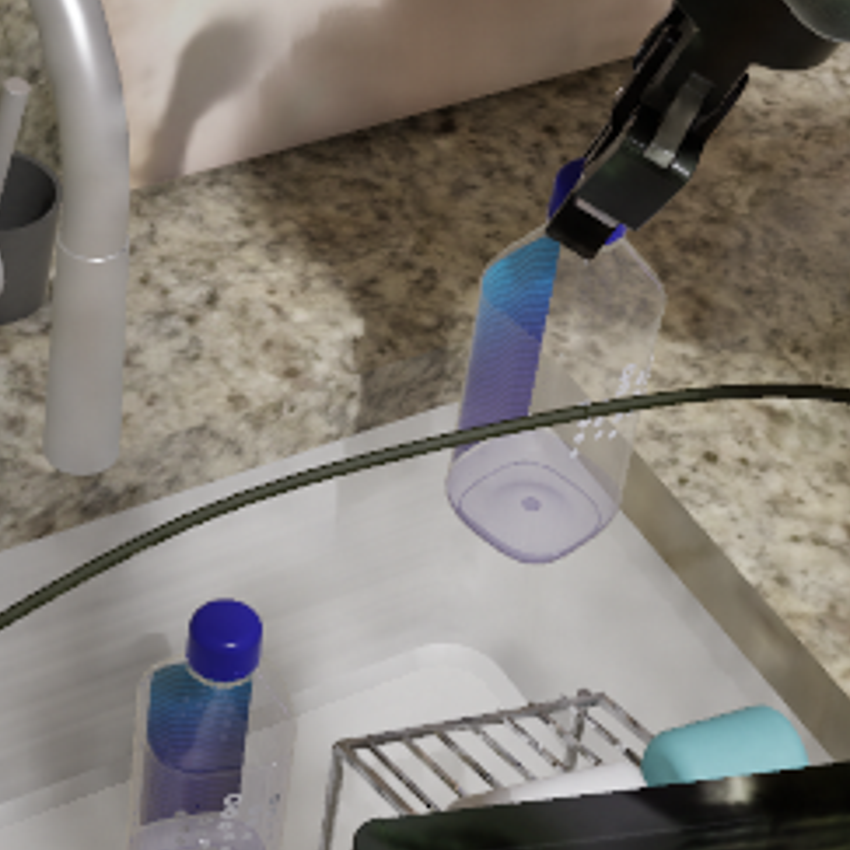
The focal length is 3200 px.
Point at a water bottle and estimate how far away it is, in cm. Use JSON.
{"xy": [236, 788], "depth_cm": 135.4}
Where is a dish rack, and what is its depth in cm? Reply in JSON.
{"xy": [411, 736], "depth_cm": 129.9}
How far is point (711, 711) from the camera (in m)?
1.424
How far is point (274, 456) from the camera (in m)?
1.401
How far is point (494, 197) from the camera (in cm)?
150.8
